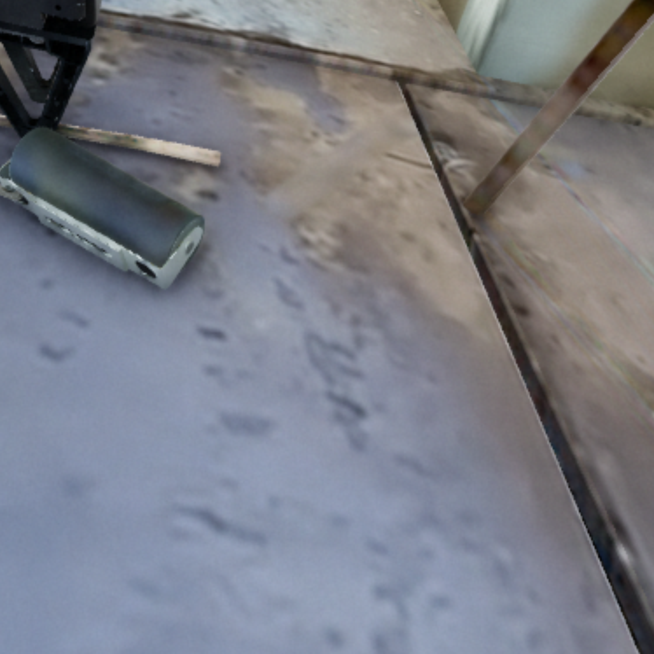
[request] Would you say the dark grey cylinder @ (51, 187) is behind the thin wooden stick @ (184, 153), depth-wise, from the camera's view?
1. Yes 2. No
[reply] 2.
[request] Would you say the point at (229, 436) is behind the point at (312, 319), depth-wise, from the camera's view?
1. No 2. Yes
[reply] 1.
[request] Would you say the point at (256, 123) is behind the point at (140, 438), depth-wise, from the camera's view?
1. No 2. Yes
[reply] 2.
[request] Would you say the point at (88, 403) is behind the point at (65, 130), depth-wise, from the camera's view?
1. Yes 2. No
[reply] 2.
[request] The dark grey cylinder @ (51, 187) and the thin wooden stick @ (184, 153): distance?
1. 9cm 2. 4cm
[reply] 1.
